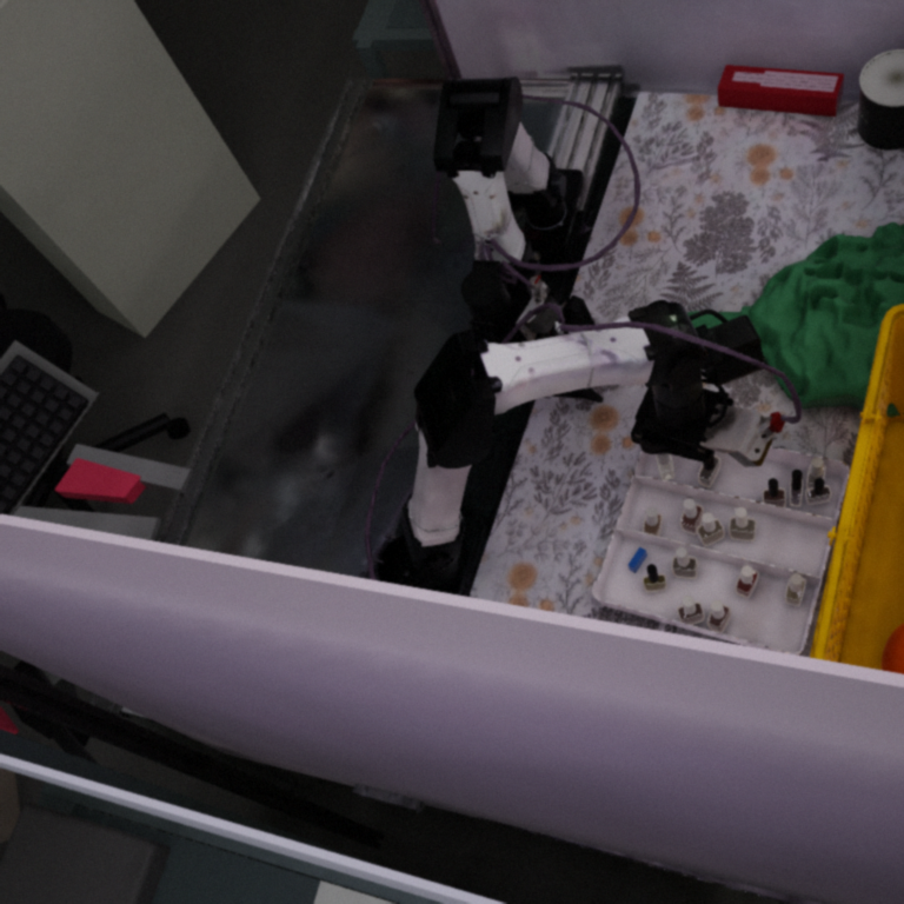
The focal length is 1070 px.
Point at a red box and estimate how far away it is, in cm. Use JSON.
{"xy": [772, 90], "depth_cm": 166.7}
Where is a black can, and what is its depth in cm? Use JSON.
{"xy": [876, 118], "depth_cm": 156.3}
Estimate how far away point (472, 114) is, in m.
1.343
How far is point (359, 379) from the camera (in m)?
1.682
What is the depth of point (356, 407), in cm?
165.9
